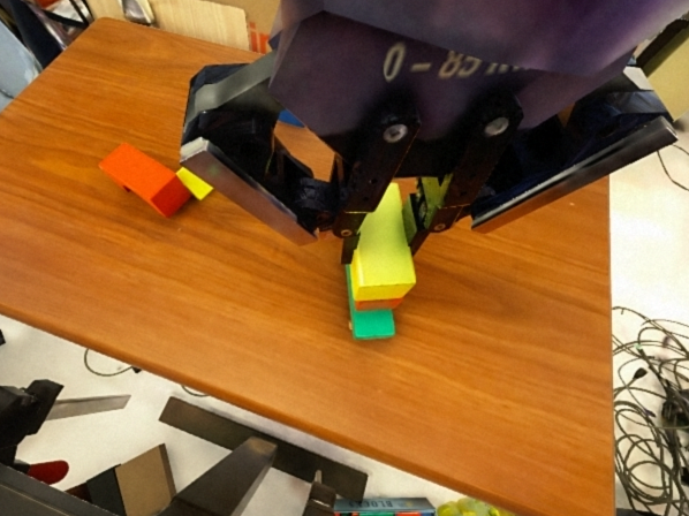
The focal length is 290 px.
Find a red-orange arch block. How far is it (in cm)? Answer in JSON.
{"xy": [127, 167], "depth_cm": 23.2}
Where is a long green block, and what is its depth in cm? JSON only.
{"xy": [362, 325], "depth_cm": 20.3}
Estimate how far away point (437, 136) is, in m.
0.08
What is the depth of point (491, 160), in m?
0.08
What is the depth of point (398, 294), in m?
0.16
